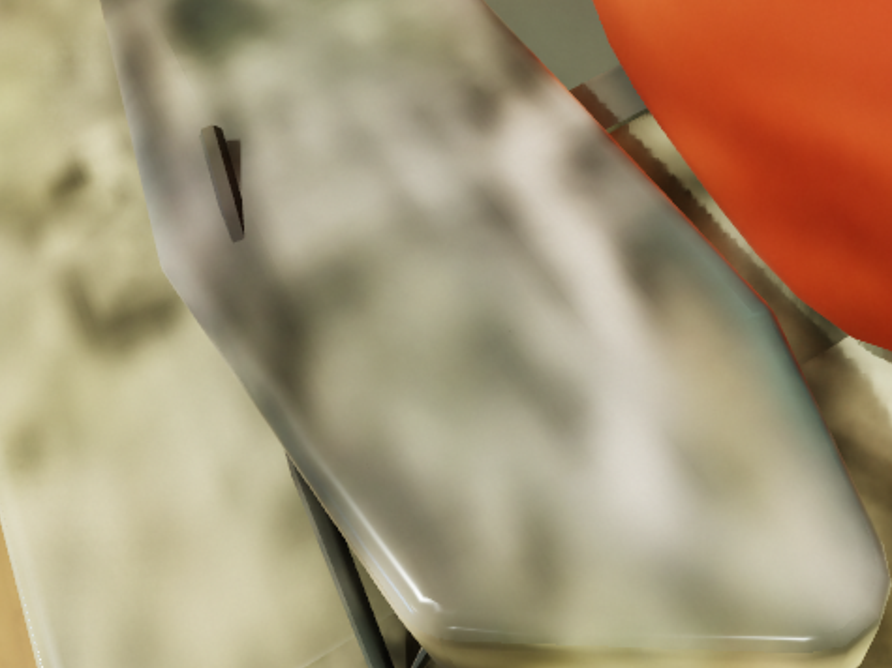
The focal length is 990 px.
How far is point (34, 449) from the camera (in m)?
0.224
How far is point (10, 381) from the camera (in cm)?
23.6
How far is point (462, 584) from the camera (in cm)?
15.5
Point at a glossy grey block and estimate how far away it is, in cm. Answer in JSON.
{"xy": [260, 38], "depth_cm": 24.1}
